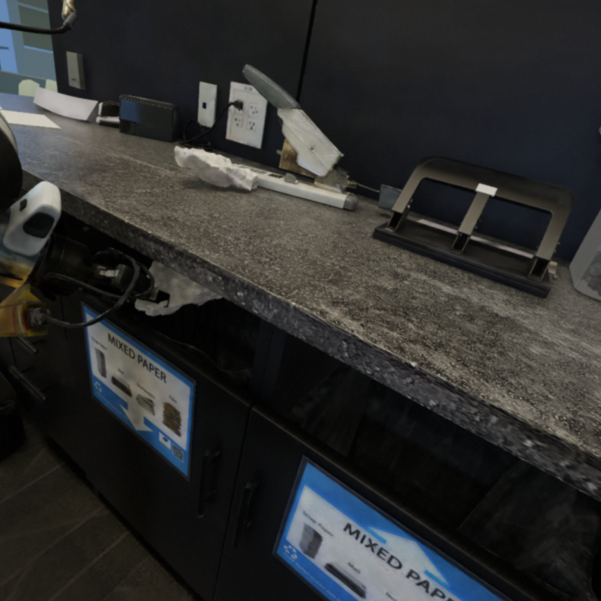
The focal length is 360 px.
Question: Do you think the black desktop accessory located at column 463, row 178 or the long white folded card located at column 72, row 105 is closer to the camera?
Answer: the black desktop accessory

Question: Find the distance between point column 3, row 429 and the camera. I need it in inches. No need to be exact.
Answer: 37 inches

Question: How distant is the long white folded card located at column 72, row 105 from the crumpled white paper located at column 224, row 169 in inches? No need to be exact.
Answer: 32 inches

